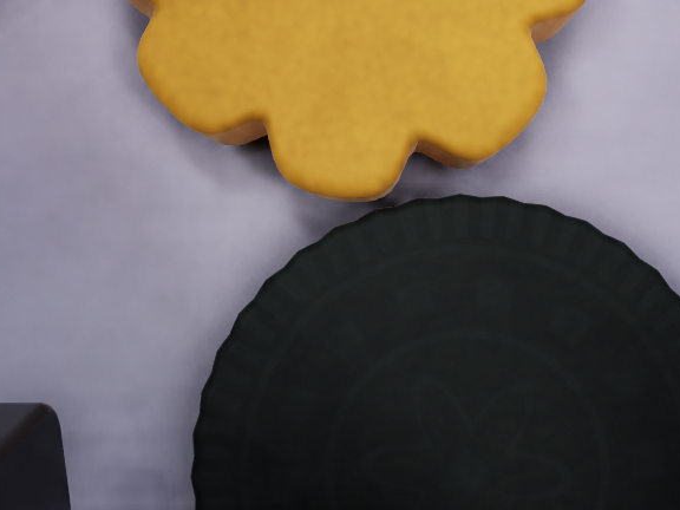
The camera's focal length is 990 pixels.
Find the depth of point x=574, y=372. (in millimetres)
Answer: 81 millimetres
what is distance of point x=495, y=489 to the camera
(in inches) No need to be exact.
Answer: 3 inches
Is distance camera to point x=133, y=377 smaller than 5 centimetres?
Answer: no
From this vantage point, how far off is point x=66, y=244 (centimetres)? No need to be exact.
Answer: 10 centimetres
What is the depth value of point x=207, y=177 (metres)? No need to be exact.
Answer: 0.09 metres
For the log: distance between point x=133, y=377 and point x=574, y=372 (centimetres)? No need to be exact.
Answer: 4 centimetres
